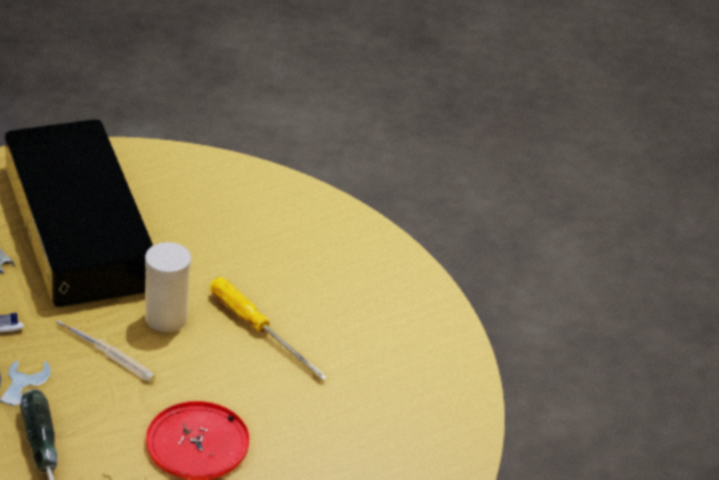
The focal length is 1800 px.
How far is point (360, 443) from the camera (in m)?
2.14
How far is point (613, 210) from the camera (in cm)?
376.2
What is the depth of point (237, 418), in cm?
214.3
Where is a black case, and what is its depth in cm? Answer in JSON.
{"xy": [55, 192], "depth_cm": 234.4}
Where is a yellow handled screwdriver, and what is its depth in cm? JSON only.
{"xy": [244, 310], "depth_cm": 226.7}
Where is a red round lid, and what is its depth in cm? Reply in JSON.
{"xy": [229, 456], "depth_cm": 210.1}
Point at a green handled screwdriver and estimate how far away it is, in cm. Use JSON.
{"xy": [44, 452], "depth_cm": 204.4}
